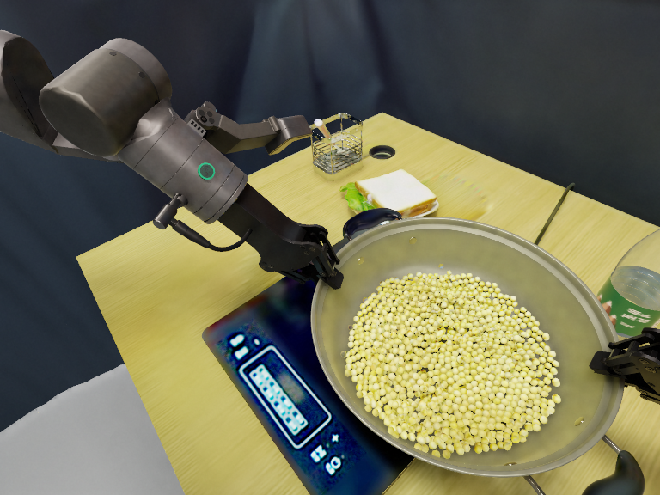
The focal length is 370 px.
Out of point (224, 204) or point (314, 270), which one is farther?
point (314, 270)

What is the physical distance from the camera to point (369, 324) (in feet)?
1.411

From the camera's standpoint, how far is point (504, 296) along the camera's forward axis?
439 millimetres

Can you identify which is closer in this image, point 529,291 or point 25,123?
point 25,123

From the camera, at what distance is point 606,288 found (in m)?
0.423

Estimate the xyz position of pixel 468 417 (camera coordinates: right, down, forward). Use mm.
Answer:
(133, 162, 350)

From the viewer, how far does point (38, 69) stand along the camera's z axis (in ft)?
0.919

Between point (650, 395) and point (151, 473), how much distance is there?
4.100ft

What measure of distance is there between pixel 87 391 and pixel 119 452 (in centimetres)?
28.1

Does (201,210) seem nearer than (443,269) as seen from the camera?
Yes

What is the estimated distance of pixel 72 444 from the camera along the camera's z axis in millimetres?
1164

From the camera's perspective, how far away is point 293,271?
1.277 feet

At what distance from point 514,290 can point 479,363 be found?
0.346 feet

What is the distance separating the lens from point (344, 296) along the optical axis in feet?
1.415

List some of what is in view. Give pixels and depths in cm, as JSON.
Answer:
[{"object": "metal pot", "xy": [542, 283], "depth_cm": 40.6}, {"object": "metal wire basket", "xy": [348, 164], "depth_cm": 81.9}]

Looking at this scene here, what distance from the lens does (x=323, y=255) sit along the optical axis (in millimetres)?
346

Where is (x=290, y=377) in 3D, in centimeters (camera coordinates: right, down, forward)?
(-4.6, 15.1, 42.6)

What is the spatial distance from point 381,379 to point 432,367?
5.6 centimetres
